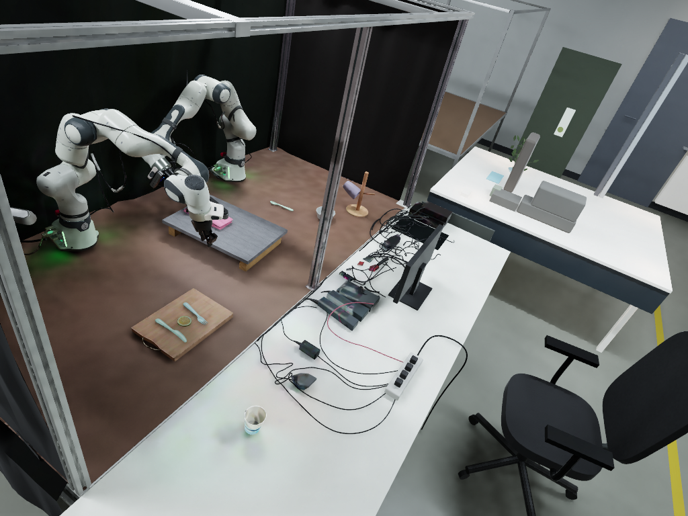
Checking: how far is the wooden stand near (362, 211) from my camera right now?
~2.83m
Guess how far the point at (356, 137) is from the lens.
~3.01m
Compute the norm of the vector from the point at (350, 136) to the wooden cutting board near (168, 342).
~1.92m
